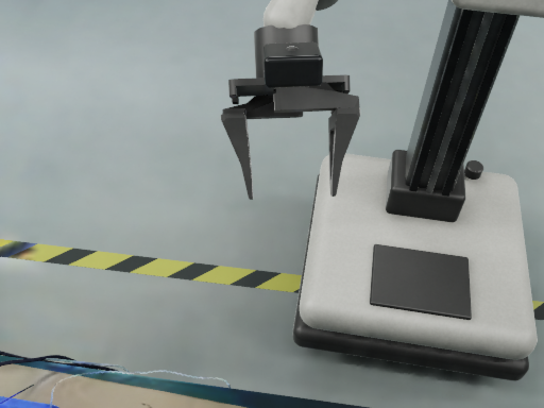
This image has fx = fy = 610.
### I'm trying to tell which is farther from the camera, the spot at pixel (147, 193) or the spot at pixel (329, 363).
The spot at pixel (147, 193).

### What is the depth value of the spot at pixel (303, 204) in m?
1.64 m.

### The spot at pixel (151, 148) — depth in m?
1.76 m.

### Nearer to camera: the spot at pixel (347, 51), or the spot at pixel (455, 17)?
The spot at pixel (455, 17).

